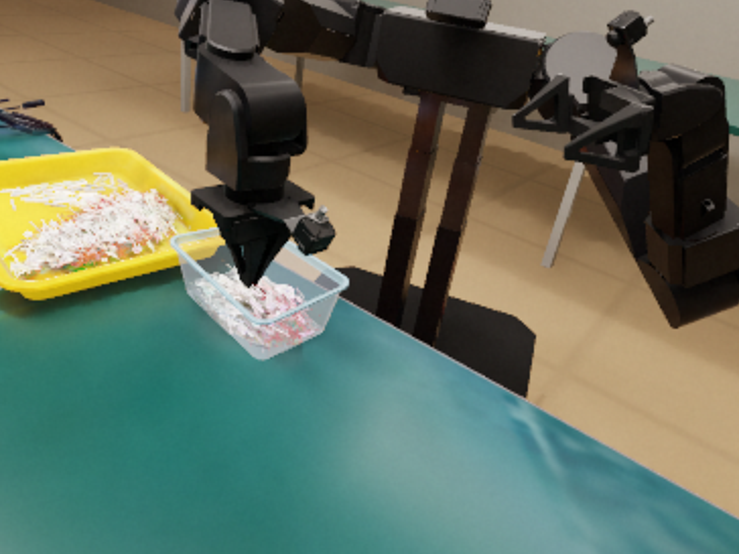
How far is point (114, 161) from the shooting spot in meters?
0.887

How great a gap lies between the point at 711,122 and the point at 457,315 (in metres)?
1.004

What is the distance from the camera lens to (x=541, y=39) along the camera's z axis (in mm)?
953

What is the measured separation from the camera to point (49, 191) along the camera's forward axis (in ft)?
2.644

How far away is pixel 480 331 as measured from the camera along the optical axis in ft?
5.188

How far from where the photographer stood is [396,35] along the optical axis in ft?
3.252

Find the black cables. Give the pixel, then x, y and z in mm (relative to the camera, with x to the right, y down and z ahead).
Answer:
(47, 128), at (-536, -246, 979)

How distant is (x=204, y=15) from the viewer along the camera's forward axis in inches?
23.38

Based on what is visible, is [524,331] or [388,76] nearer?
[388,76]

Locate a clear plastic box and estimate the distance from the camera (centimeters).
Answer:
(315, 313), 59.3 centimeters

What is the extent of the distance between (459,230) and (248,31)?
2.501 feet

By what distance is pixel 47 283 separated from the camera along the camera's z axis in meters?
0.576

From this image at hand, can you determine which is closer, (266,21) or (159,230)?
(266,21)

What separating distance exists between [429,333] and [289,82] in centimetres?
93.4

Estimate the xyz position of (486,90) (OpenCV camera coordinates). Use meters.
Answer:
(0.191, -0.306, 0.986)

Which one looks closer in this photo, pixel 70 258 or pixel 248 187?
pixel 248 187

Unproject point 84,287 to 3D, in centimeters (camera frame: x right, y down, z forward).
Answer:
(-29.9, 1.1, 62.5)

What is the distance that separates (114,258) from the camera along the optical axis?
689 mm

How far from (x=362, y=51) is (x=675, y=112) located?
0.555 metres
